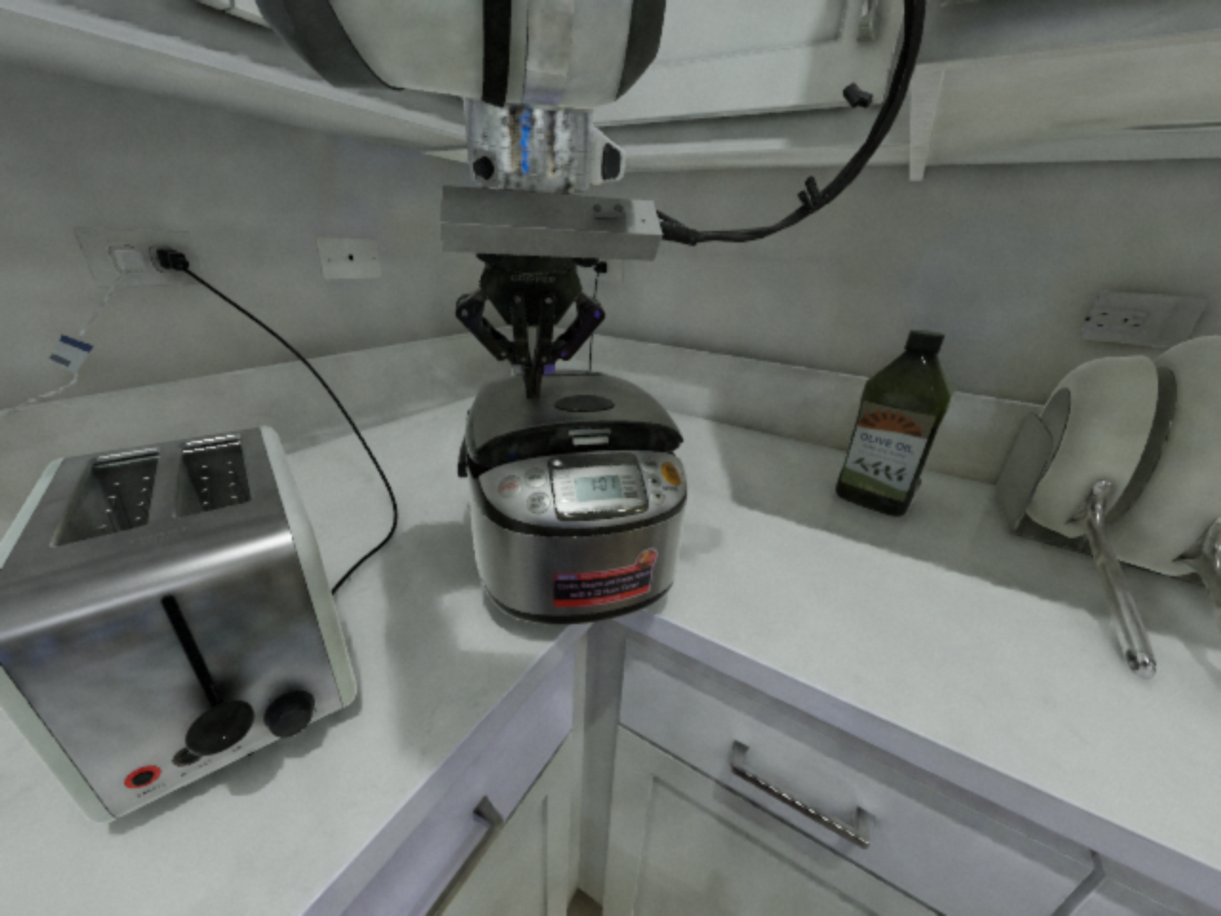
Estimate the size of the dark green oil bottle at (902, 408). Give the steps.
True size ≈ 24.6 cm
Edges: (869, 509), (921, 354)
Size in the image = √((921 - 869)² + (509 - 354)²) = 163 px
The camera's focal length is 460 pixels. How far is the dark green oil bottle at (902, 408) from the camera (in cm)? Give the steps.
Depth = focal length · true size / size in the image = 460 · 24.6 / 163 = 69.4 cm
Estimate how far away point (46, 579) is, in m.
0.24
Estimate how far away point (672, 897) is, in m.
0.74
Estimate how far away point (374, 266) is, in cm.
87.7
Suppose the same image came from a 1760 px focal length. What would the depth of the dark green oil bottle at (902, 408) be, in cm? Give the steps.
Depth = focal length · true size / size in the image = 1760 · 24.6 / 163 = 265.6 cm
